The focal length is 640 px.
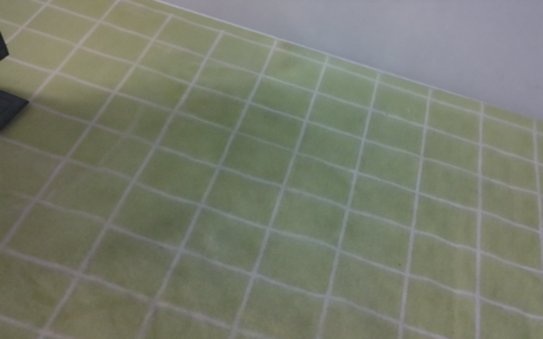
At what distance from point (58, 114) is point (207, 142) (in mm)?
107

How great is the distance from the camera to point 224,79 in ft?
1.696

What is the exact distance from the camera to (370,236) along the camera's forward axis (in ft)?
1.420

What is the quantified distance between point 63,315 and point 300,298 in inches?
5.39

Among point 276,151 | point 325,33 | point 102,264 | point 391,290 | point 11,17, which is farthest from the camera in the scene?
point 325,33

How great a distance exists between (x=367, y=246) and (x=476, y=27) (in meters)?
0.221

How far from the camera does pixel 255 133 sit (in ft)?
1.576

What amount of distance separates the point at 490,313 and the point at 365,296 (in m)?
0.084

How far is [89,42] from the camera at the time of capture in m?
0.514

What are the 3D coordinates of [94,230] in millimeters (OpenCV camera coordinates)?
(-108, 38, 390)

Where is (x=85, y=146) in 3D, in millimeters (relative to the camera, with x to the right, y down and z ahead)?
(-128, -15, 436)

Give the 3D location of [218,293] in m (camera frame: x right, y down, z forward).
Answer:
(-0.031, 0.074, 0.378)

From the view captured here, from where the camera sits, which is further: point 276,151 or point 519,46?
point 519,46

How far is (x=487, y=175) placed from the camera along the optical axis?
501 millimetres

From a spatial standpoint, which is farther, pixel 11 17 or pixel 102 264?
pixel 11 17

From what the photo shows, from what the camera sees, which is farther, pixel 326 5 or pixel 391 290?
pixel 326 5

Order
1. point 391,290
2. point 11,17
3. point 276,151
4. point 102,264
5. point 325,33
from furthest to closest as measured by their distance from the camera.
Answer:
point 325,33
point 11,17
point 276,151
point 391,290
point 102,264

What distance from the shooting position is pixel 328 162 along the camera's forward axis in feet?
1.558

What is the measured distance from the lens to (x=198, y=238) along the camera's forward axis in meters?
0.403

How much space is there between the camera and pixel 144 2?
569mm

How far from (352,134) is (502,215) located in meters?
0.128

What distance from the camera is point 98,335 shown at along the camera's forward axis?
1.130ft

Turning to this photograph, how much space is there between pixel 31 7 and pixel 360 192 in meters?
0.313
